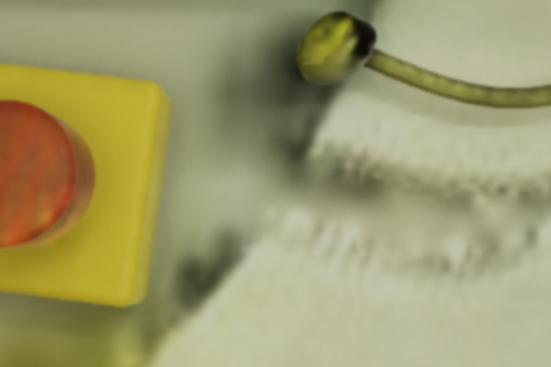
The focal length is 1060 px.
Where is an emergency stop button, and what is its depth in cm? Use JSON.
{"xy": [37, 199], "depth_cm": 26.8}
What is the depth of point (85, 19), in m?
0.36
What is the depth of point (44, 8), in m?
0.36
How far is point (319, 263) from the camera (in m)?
0.35
